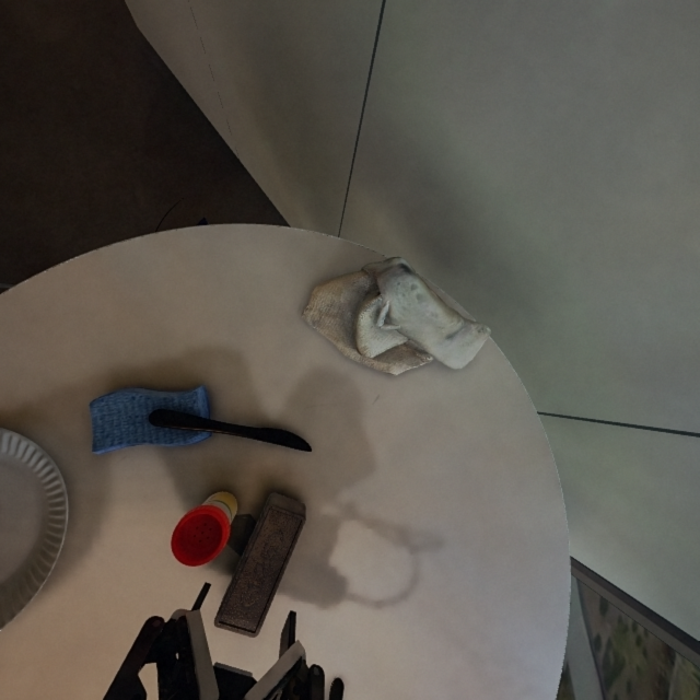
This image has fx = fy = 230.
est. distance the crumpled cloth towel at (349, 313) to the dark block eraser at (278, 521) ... 27 centimeters
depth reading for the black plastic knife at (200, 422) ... 26 centimeters
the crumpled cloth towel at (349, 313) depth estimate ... 33 centimeters
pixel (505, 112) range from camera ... 37 centimeters
